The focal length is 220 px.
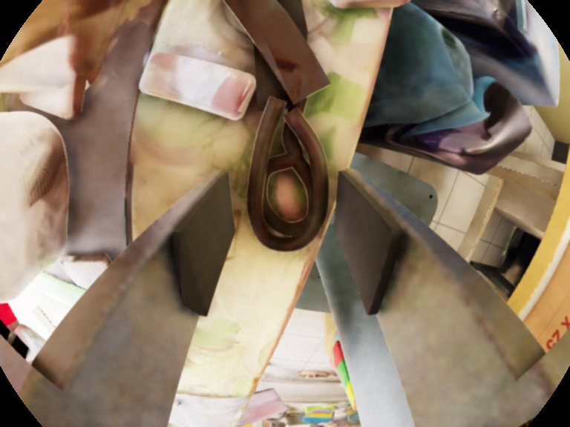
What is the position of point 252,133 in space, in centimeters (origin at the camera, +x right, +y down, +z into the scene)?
(-1.4, -3.6, 9.5)

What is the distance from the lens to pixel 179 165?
99 mm

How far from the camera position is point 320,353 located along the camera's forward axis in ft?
4.317

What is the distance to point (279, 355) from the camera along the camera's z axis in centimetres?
131.0

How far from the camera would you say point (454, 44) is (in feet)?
0.410

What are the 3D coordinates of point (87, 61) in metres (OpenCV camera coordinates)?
(-0.107, -0.082, 0.065)

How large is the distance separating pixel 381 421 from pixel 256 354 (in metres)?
0.173

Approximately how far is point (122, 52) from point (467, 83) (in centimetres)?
28.5

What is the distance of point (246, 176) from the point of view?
0.334 ft

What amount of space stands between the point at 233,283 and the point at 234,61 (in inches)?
4.64

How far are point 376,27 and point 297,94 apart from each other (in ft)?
0.197

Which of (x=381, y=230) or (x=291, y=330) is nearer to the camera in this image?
(x=381, y=230)

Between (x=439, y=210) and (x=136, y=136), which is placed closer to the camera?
(x=136, y=136)

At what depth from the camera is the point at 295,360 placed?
1340 millimetres

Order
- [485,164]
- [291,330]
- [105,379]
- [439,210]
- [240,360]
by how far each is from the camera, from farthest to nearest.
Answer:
[291,330]
[439,210]
[485,164]
[240,360]
[105,379]

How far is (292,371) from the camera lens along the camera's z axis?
1.398 meters

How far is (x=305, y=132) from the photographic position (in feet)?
0.271
